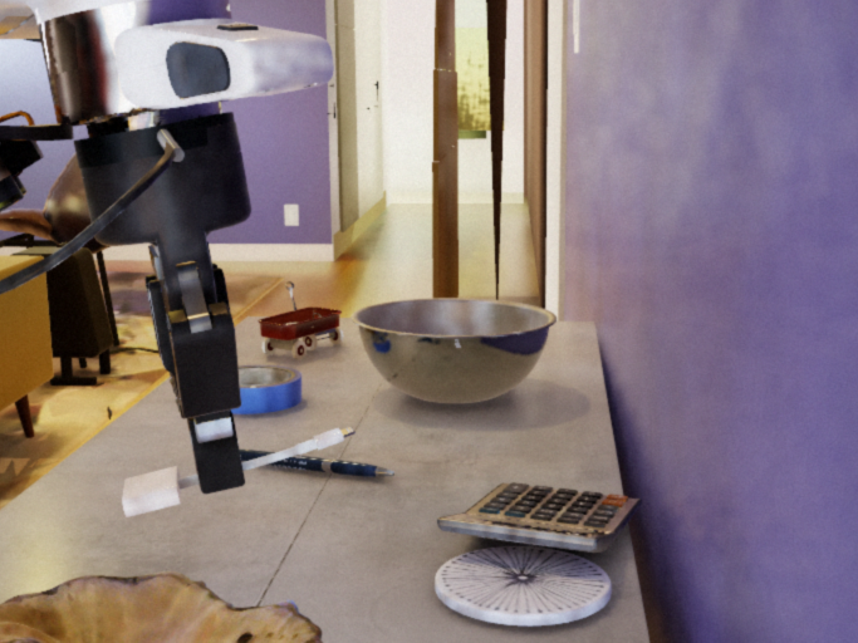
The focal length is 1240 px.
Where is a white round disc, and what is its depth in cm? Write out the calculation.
Position in the image: (530, 588)
Opposite edges: (434, 585), (611, 585)
Size in pixels = 611 - 434 = 177 px
Actual size ≈ 10.3 cm
Distance = focal length × actual size / size in pixels = 1240 × 10.3 / 177 = 72.2 cm
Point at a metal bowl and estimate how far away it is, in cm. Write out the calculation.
Position in the image: (413, 344)
Opposite edges: (365, 350), (543, 350)
Size in pixels = 543 - 365 = 178 px
Actual size ≈ 16.6 cm
Distance = focal length × actual size / size in pixels = 1240 × 16.6 / 178 = 115.6 cm
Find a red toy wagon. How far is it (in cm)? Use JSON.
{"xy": [304, 317], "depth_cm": 142.1}
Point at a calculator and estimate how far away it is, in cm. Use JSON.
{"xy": [591, 526], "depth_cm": 79.5}
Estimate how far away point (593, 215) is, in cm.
156.2
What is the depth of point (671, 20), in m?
0.803
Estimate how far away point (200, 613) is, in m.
0.600
